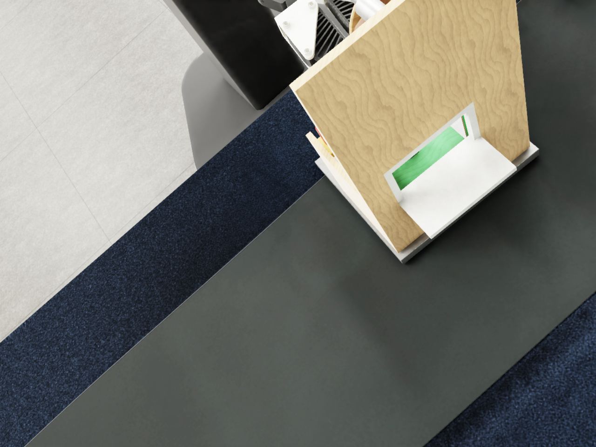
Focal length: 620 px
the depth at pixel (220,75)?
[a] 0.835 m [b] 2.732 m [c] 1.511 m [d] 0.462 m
[c] 1.511 m
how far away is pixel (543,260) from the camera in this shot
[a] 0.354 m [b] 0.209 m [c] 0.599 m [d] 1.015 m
[c] 0.599 m
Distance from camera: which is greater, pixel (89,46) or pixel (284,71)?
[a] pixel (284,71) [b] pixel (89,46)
[b] pixel (89,46)
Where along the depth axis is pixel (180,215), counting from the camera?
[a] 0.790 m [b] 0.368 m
[a] 0.790 m
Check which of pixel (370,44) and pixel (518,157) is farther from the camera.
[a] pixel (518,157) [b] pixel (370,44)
[a] pixel (518,157)
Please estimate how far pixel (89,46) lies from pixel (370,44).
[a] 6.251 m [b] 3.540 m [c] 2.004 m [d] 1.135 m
[c] 2.004 m
